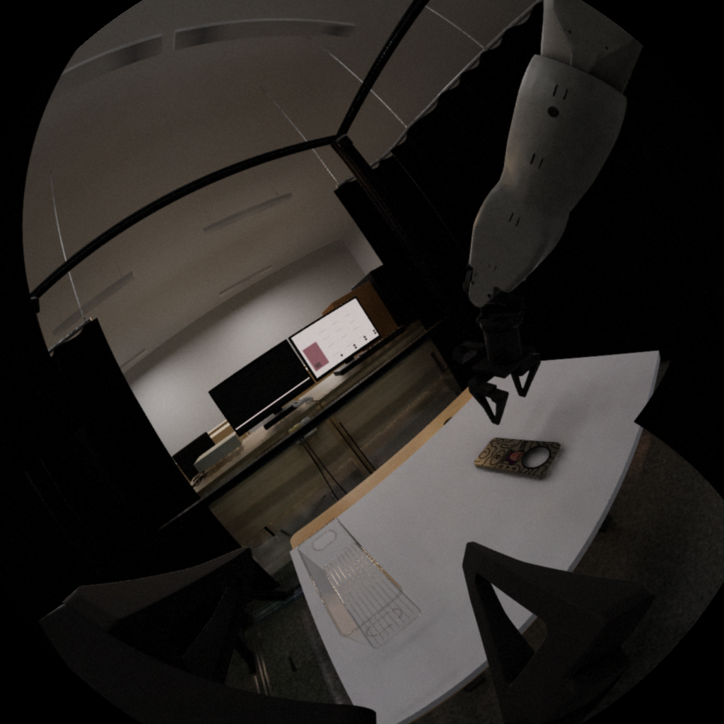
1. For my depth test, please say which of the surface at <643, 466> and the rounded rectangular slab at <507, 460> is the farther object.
The surface at <643, 466>, I'd say.
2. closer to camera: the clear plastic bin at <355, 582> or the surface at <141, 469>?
The nearer one is the clear plastic bin at <355, 582>.
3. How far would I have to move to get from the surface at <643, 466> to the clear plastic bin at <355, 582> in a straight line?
41.2 inches
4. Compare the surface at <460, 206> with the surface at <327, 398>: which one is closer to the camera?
I'd say the surface at <460, 206>.
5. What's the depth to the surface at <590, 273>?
About 41.0 inches.
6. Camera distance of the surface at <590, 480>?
It's about 12.1 inches away.
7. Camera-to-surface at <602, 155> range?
5.9 inches from the camera.
